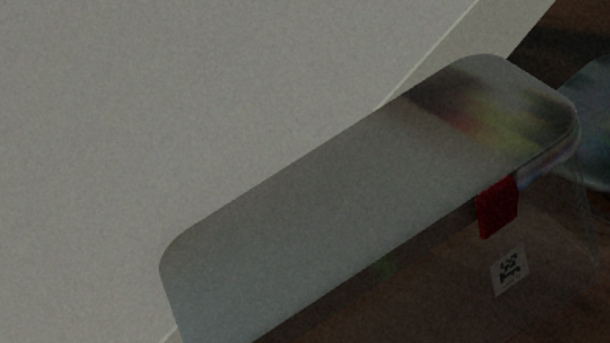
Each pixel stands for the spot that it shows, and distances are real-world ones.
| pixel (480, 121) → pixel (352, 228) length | 10.0 centimetres |
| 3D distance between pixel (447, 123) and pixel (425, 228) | 8.1 centimetres |
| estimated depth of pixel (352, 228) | 42.0 centimetres |
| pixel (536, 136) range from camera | 41.3 centimetres |
